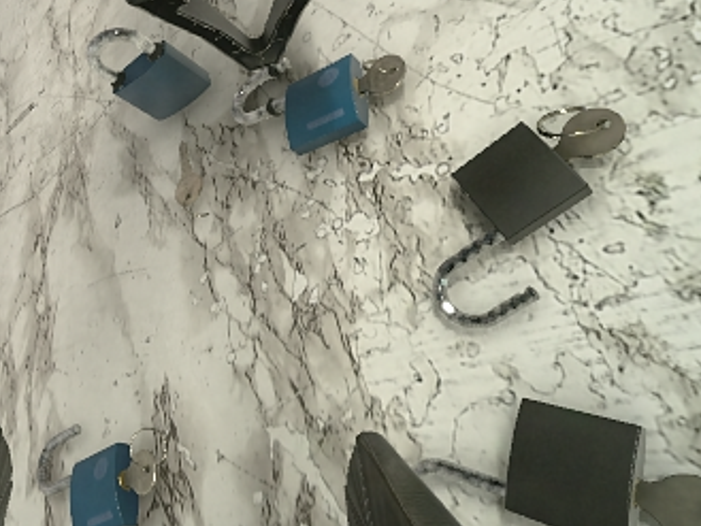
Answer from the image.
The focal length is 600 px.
* **depth reading for the blue padlock @ (331, 101):** 0.266 m
* **depth reading for point (131, 175):** 0.351 m
* **less depth (the silver key @ (665, 497) vs point (312, 124)):** The silver key @ (665, 497)
* **point (154, 303) camera depth:** 0.309 m
* **dist the blue padlock @ (331, 101) to the silver key @ (665, 497):** 0.173 m
* **point (131, 175) ↔ point (540, 467) distance:** 0.266 m
* **point (476, 401)-point (154, 128) closer to camera:** Point (476, 401)
* **estimated depth of point (540, 467):** 0.194 m
